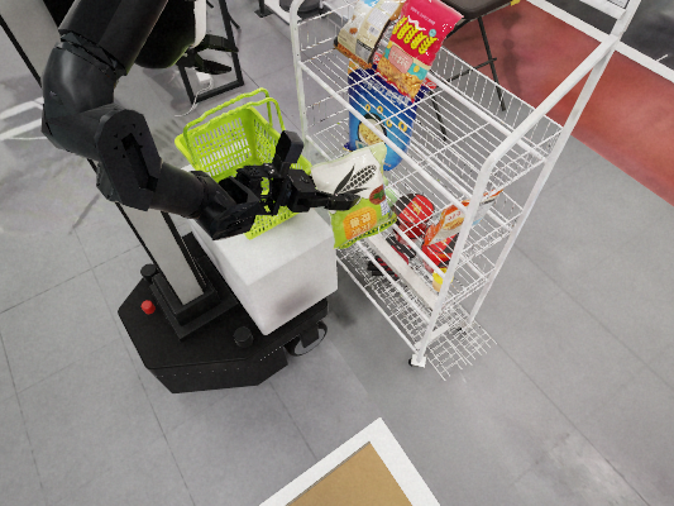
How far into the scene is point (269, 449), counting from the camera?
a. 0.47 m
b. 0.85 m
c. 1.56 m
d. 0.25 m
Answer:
c
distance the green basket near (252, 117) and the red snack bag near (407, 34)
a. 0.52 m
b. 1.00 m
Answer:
a
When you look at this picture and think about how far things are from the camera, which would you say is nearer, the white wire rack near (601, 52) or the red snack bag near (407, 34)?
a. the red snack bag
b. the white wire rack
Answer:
b
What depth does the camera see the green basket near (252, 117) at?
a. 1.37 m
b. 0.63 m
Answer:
a
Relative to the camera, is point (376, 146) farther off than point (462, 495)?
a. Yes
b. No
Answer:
b
